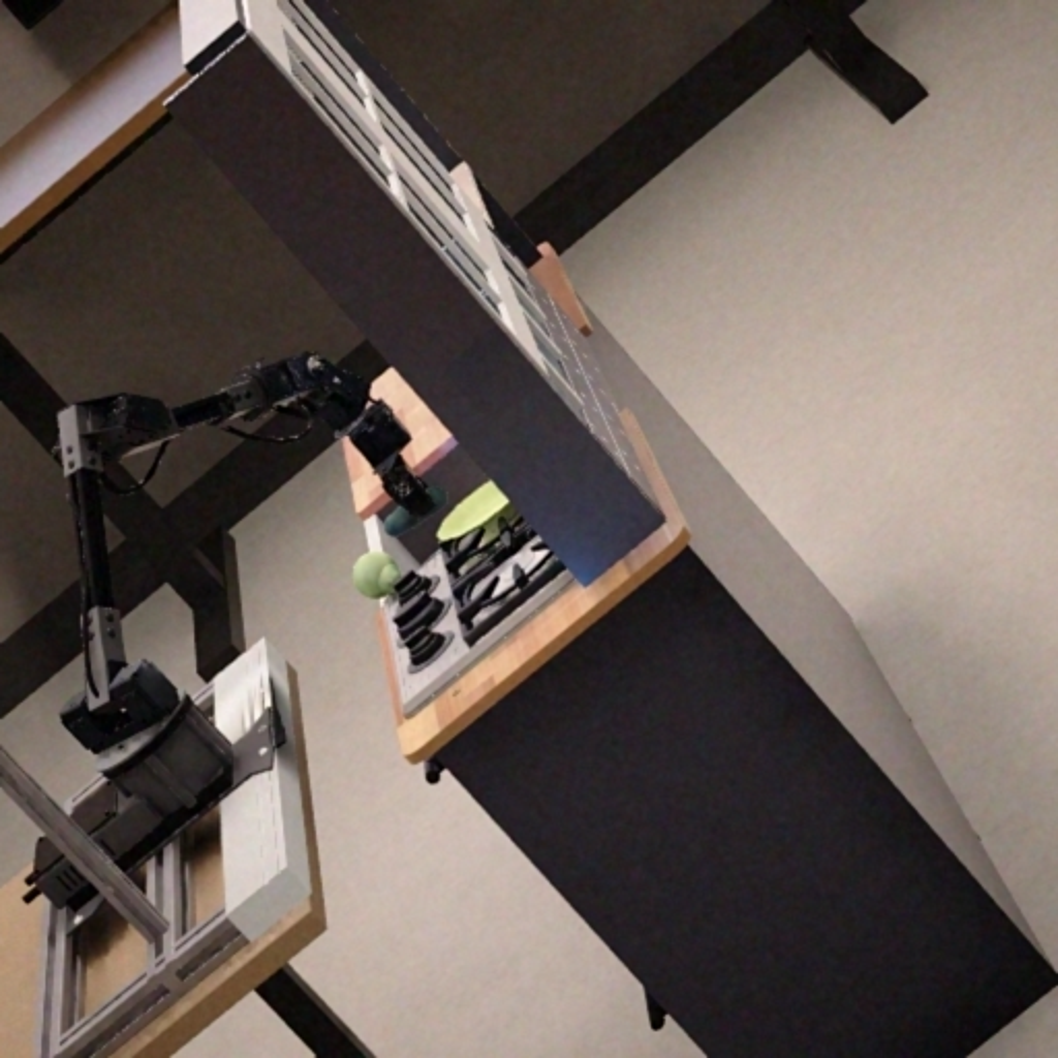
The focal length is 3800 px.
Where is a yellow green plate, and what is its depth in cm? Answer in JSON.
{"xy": [461, 515], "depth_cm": 328.8}
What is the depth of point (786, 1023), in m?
3.158
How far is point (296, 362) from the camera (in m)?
3.509
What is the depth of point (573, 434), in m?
2.998
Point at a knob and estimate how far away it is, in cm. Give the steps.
Location: (426, 616)
Edge pixels: (398, 634), (435, 597)
Size in the image = sqrt((435 - 398)**2 + (634 - 597)**2) = 52 px
Real size ~ 4.4 cm
Depth = focal length * real size / size in the image = 3800 * 4.4 / 52 = 321.5 cm
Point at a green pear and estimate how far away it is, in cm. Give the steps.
Location: (375, 569)
Edge pixels: (359, 591), (392, 558)
Size in the image = sqrt((392 - 359)**2 + (591 - 558)**2) = 47 px
Real size ~ 4.1 cm
Depth = focal length * real size / size in the image = 3800 * 4.1 / 47 = 331.5 cm
